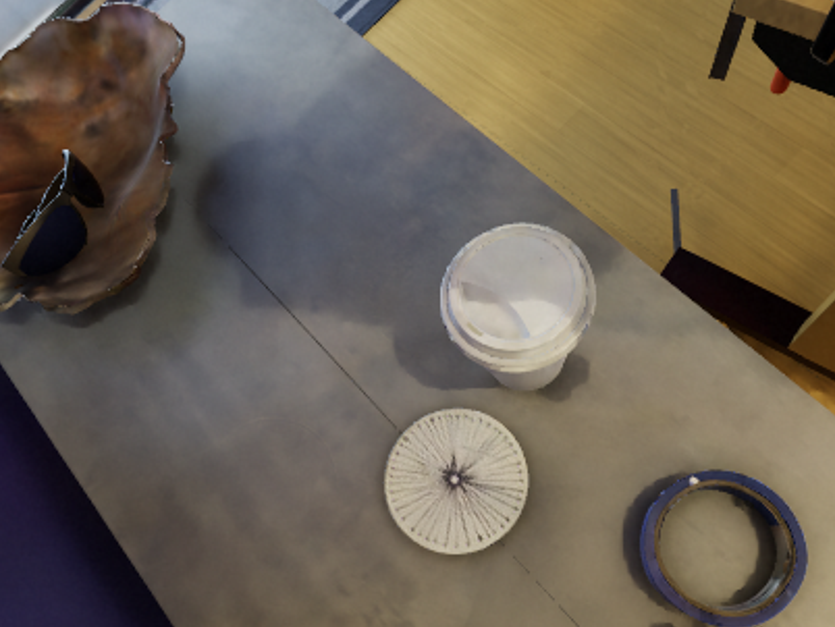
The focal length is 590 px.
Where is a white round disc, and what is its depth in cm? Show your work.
Location: (437, 499)
Endpoints: (455, 409), (455, 553)
Apparent size = 553 - 409 = 144 px
Real size ≈ 10.3 cm
Distance = focal length * real size / apparent size = 590 * 10.3 / 144 = 42.2 cm
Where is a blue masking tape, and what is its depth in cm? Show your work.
Location: (771, 511)
Endpoints: (670, 604), (778, 495)
Apparent size = sqrt((778 - 670)^2 + (604 - 495)^2) = 153 px
Real size ≈ 9.6 cm
Distance = focal length * real size / apparent size = 590 * 9.6 / 153 = 37.0 cm
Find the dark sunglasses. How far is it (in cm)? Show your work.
Location: (52, 231)
Endpoints: (32, 275), (89, 170)
Apparent size = sqrt((89 - 32)^2 + (275 - 170)^2) = 119 px
Real size ≈ 10.6 cm
Distance = focal length * real size / apparent size = 590 * 10.6 / 119 = 52.6 cm
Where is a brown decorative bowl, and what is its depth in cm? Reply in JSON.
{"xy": [63, 65], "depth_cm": 56.3}
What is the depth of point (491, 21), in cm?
146.5
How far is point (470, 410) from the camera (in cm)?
43.1
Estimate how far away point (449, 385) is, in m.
0.45
